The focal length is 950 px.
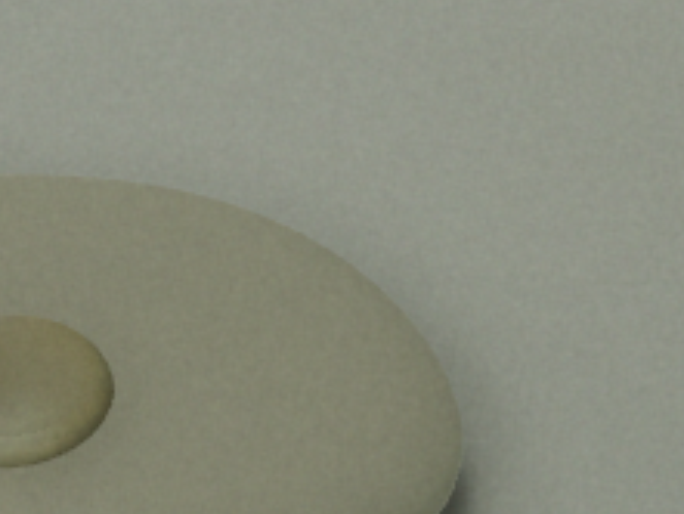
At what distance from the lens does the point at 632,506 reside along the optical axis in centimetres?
8.9

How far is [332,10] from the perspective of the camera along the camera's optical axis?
19.8 centimetres

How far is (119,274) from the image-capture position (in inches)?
3.39

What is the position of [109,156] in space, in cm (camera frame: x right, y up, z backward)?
(-3.3, 1.4, -13.1)

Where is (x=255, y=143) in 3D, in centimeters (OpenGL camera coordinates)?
(-1.3, 1.7, -14.0)

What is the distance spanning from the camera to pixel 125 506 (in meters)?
0.065

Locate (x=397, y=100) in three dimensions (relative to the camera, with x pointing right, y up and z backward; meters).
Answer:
(0.008, 0.025, -0.161)

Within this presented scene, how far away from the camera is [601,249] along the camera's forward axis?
0.417 ft

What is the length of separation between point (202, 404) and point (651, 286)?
0.065 metres

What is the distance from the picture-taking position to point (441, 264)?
11.8 cm

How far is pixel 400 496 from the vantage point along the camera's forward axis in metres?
0.074

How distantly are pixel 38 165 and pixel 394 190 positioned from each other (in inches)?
1.91

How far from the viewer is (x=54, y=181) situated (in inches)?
3.97

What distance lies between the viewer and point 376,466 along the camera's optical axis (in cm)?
7.4
